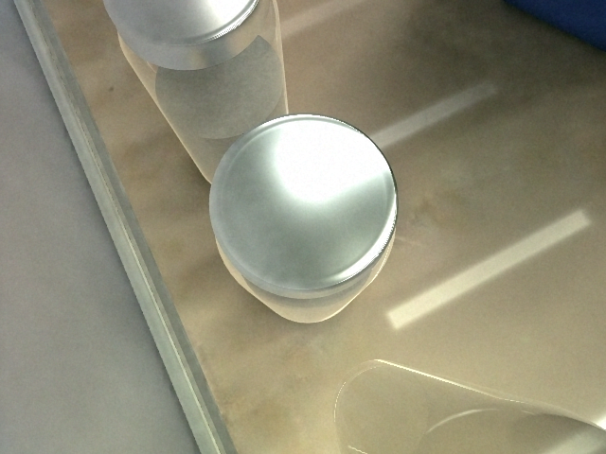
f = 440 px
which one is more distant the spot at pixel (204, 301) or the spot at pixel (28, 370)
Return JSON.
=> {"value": "spot at pixel (204, 301)"}
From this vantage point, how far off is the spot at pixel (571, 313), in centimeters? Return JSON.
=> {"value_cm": 26.7}
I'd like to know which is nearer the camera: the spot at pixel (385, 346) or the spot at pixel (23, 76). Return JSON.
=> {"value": "spot at pixel (385, 346)"}
